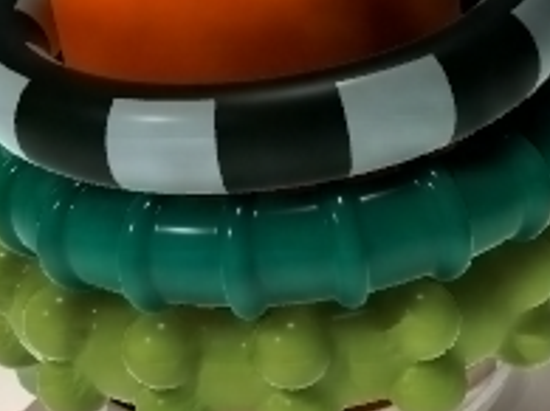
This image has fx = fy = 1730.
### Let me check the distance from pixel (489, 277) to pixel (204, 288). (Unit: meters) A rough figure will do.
In the real scene, pixel (489, 277) and pixel (204, 288) are separated by 0.03 metres, point to point.

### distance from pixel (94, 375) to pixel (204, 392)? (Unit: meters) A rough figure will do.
A straight line from pixel (94, 375) to pixel (204, 392) would be 0.01 metres long.

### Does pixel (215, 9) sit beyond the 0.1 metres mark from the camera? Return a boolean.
True

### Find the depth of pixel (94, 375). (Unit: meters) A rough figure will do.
Pixel (94, 375) lies at roughly 0.16 metres from the camera.

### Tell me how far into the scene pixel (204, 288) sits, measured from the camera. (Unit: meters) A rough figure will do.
In this image, the depth of pixel (204, 288) is roughly 0.15 metres.

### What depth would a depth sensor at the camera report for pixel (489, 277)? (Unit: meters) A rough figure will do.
From where the picture was taken, pixel (489, 277) is about 0.16 metres away.

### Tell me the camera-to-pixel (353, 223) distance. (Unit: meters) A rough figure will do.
The estimated depth of pixel (353, 223) from the camera is 0.15 metres.

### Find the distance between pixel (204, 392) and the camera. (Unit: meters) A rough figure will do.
The camera is separated from pixel (204, 392) by 0.15 metres.

